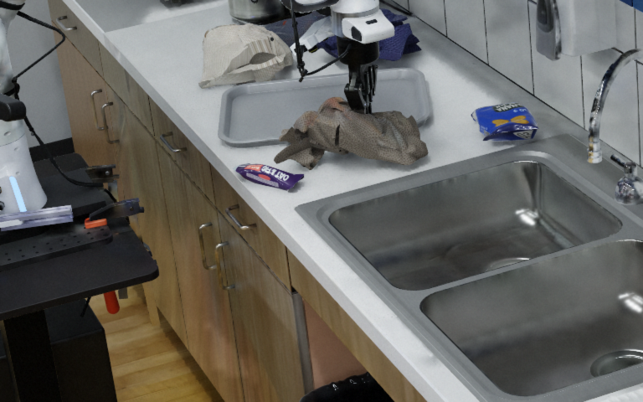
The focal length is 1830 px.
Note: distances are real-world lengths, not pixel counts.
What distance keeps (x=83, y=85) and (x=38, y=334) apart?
1375 millimetres

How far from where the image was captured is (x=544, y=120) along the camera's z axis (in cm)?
348.8

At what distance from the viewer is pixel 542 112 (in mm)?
3522

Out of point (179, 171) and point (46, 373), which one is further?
point (179, 171)

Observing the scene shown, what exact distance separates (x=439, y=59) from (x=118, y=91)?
0.901 metres

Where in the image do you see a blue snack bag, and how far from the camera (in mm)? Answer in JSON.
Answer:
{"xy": [508, 121], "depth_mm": 3408}

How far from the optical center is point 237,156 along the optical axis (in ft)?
11.452

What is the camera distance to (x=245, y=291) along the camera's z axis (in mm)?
3692

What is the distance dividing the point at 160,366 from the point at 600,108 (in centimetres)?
197.0

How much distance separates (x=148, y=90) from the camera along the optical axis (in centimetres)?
391.9

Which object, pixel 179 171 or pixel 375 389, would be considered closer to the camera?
pixel 375 389

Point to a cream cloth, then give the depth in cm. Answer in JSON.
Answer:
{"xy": [224, 43], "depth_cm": 382.8}

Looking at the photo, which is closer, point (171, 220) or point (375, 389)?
point (375, 389)

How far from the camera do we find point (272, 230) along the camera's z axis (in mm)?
3261

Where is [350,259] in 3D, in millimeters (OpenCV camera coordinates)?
(48, 97, 3041)

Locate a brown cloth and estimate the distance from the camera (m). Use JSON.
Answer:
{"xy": [346, 126], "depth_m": 3.305}

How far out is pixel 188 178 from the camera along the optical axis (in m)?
3.909

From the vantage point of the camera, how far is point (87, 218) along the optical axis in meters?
3.350

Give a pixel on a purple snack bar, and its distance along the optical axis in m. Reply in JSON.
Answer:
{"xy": [261, 172], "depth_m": 3.349}

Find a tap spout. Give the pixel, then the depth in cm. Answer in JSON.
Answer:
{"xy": [614, 67], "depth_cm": 281.3}

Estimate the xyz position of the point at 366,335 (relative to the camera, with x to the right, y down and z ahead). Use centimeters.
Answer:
(7.4, 22.1, 301.0)

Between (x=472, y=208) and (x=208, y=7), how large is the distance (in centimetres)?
120.4
